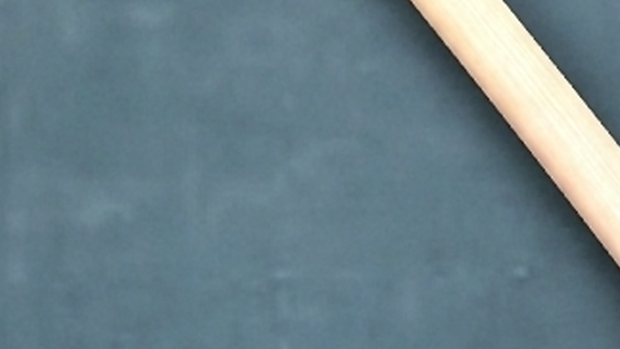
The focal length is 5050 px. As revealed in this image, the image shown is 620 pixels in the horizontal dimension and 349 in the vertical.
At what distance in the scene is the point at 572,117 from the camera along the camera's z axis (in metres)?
1.025

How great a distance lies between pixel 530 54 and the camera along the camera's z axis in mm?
1033

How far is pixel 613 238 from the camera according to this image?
1014 mm

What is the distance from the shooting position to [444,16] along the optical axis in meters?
1.041

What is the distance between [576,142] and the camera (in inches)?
40.23
